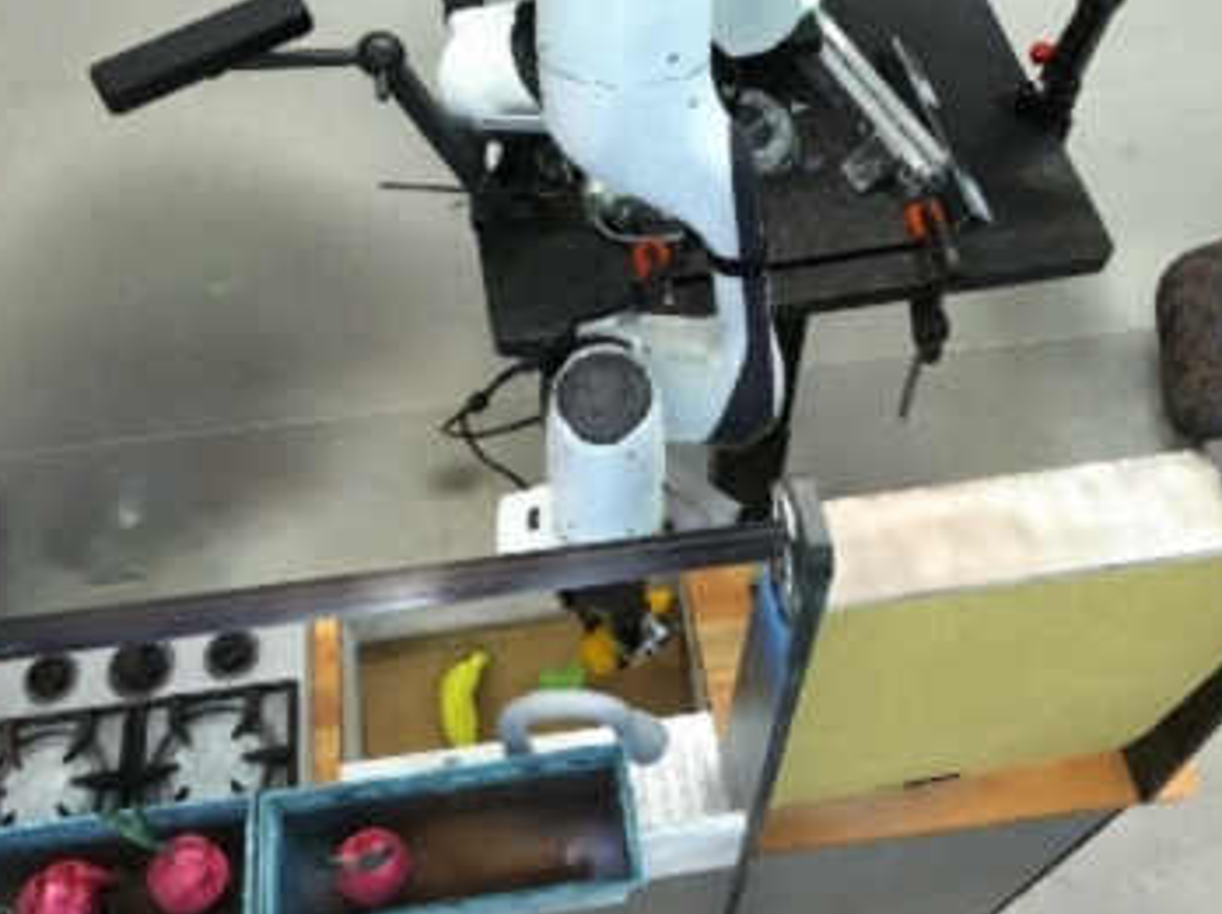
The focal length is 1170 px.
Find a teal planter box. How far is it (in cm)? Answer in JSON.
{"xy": [491, 856], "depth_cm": 85.9}
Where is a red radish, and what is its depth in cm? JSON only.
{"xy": [194, 859], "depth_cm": 80.0}
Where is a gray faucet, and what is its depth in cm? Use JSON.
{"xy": [639, 726], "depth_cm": 84.0}
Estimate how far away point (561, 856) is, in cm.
85.8
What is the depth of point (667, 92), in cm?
70.8
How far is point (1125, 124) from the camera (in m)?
2.22
